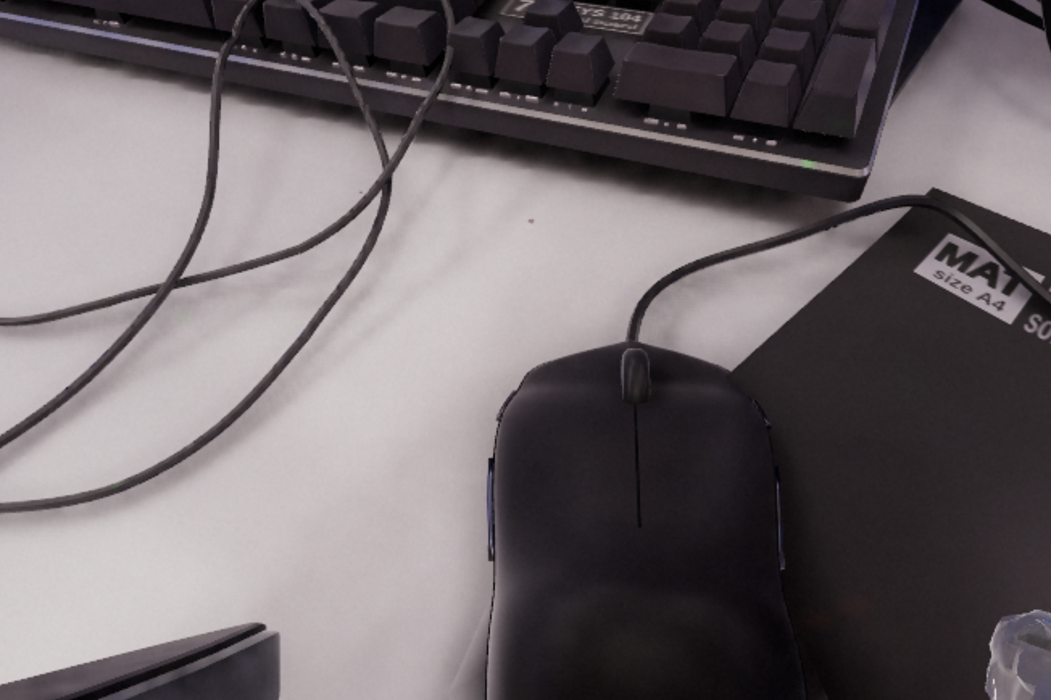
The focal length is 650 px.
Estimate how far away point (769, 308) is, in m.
0.196
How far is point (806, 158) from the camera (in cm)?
19.0
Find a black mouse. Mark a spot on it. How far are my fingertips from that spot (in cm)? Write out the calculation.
Where the fingertips would meet: at (637, 692), depth ≈ 7.5 cm
Black mouse: at (634, 639), depth ≈ 9.7 cm
Ahead = object depth − fingertip depth = 9.7 − 7.5 = 2.2 cm
Right of the fingertips ≈ 0.1 cm
Down from the fingertips ≈ 0.1 cm
Distance = √(ahead² + right² + down²) = √(2.2² + 0.1² + 0.1²) = 2.2 cm
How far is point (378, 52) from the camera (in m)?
0.223
